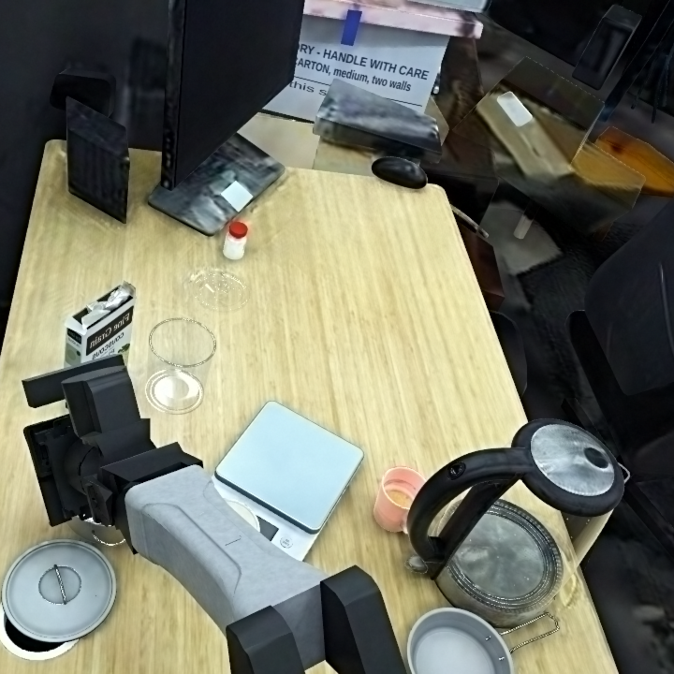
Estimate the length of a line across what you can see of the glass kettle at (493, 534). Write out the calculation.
Physical size ≈ 25.9 cm
Edges: (445, 598), (577, 425)
Apparent size = √((577 - 445)² + (598 - 425)²) = 218 px
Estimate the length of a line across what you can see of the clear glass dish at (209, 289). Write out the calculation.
Physical size ≈ 8.8 cm
Edges: (192, 292), (249, 292)
Apparent size = 249 - 192 = 57 px
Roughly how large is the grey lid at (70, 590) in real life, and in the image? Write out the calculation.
Physical size ≈ 12.1 cm
Edges: (1, 590), (117, 590)
Apparent size = 117 - 1 = 116 px
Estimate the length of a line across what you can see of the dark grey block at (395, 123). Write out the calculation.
Physical size ≈ 25.1 cm
Edges: (321, 105), (438, 134)
Apparent size = √((438 - 321)² + (134 - 105)²) = 121 px
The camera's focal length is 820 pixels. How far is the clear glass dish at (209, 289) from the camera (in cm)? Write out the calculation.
Distance = focal length × physical size / apparent size = 820 × 8.8 / 57 = 126.6 cm
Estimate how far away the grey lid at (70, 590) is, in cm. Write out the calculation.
Distance = focal length × physical size / apparent size = 820 × 12.1 / 116 = 85.5 cm
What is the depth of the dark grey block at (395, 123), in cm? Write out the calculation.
Distance = focal length × physical size / apparent size = 820 × 25.1 / 121 = 170.1 cm
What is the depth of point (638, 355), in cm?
162.0
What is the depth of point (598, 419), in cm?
237.9
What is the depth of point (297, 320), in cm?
126.7
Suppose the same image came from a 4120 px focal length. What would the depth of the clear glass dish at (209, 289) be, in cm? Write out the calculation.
Distance = focal length × physical size / apparent size = 4120 × 8.8 / 57 = 636.1 cm
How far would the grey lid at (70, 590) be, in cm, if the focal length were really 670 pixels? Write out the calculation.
Distance = focal length × physical size / apparent size = 670 × 12.1 / 116 = 69.9 cm
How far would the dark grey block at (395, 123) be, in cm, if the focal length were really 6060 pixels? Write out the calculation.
Distance = focal length × physical size / apparent size = 6060 × 25.1 / 121 = 1257.1 cm
